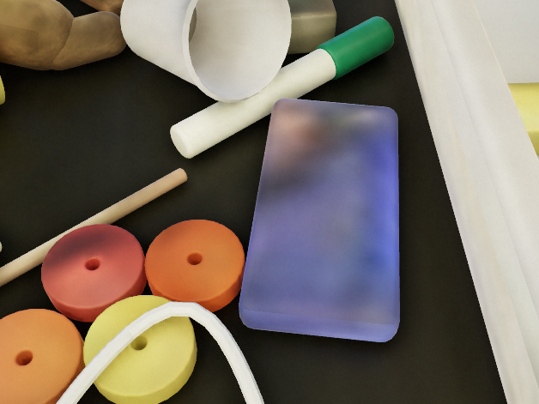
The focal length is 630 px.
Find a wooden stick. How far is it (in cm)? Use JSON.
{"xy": [120, 208], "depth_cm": 24.8}
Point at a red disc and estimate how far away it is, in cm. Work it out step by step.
Pixel: (68, 270)
Edge pixels: (48, 296), (139, 243)
Span in the image = sqrt((139 - 48)^2 + (296 - 243)^2) = 105 px
Actual span: about 3.6 cm
Depth = focal length * actual span / span in the image = 630 * 3.6 / 105 = 21.6 cm
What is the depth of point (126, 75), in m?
0.305
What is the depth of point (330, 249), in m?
0.225
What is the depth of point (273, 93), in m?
0.279
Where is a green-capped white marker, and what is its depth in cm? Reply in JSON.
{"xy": [293, 76], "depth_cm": 28.4}
